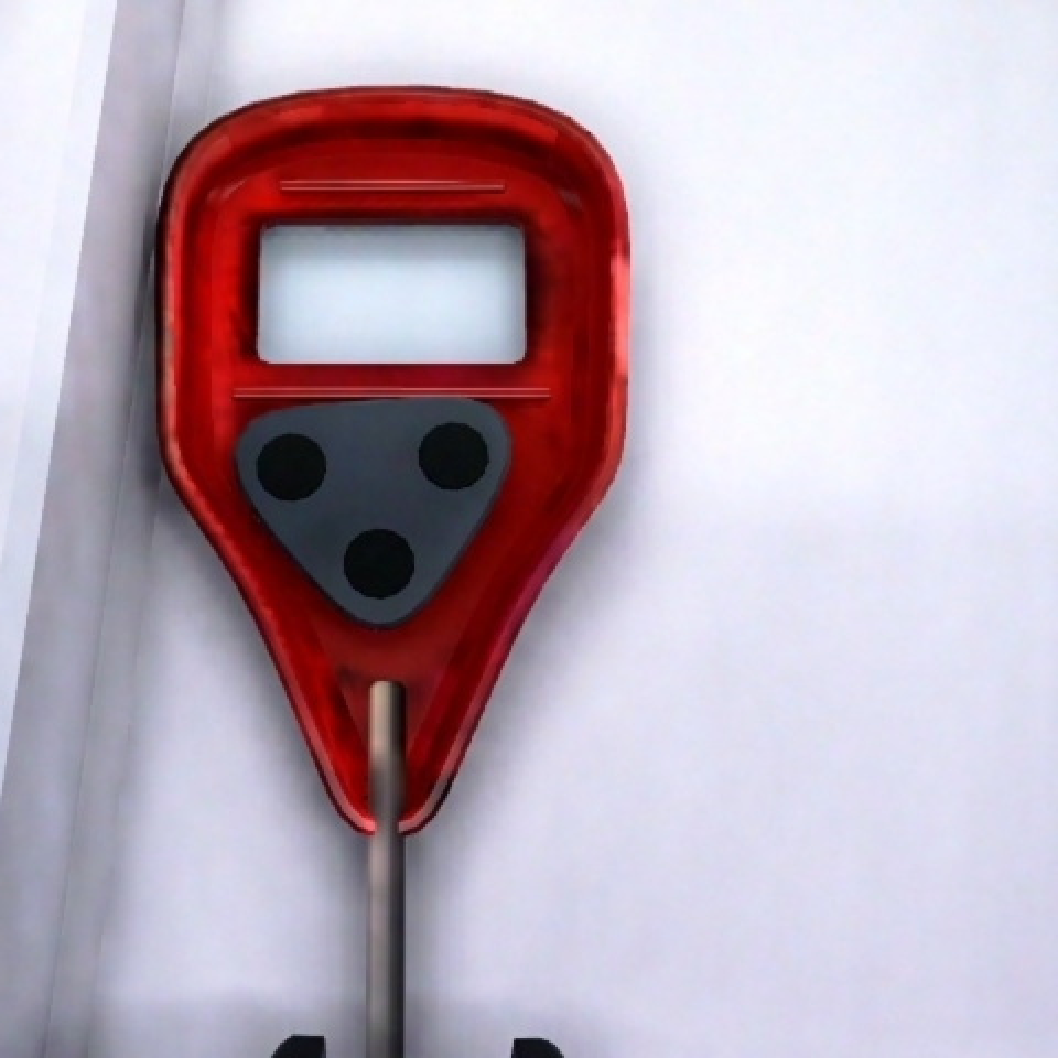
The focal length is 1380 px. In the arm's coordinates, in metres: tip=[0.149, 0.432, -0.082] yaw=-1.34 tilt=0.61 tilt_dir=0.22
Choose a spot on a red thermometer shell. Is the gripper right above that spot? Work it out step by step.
Red thermometer shell: at (521, 247)
Going straight down, the gripper lands: below the picture
Gap right in the picture: about 0.010 m
Gap up in the picture: about 0.077 m
Picture right, in the arm's axes = (cos(yaw), sin(yaw)) = (cos(-1.34), sin(-1.34)) = (0.229, -0.973)
Picture up, in the arm's axes = (-sin(yaw), cos(yaw)) = (0.973, 0.229)
Move = gap right * picture right + gap up * picture up = 0.010 * (0.229, -0.973) + 0.077 * (0.973, 0.229) = (0.077, 0.008) m
Target = tip + move = (0.149, 0.432) + (0.077, 0.008) = (0.226, 0.440) m
Length of the move = sqrt(0.077^2 + 0.008^2) = 0.077 m
Lined up (within 0.02 m)? 0.077 >= 0.02, so no
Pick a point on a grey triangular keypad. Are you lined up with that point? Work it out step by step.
Grey triangular keypad: at (351, 525)
Going straight down, the gripper lands: below the picture
Gap right in the picture: about -0.006 m
Gap up in the picture: about 0.048 m
Picture right, in the arm's axes = (cos(yaw), sin(yaw)) = (cos(-1.34), sin(-1.34)) = (0.229, -0.973)
Picture up, in the arm's axes = (-sin(yaw), cos(yaw)) = (0.973, 0.229)
Move = gap right * picture right + gap up * picture up = -0.006 * (0.229, -0.973) + 0.048 * (0.973, 0.229) = (0.045, 0.017) m
Target = tip + move = (0.149, 0.432) + (0.045, 0.017) = (0.194, 0.449) m
Length of the move = sqrt(0.045^2 + 0.017^2) = 0.048 m
Lined up (within 0.02 m)? 0.048 >= 0.02, so no
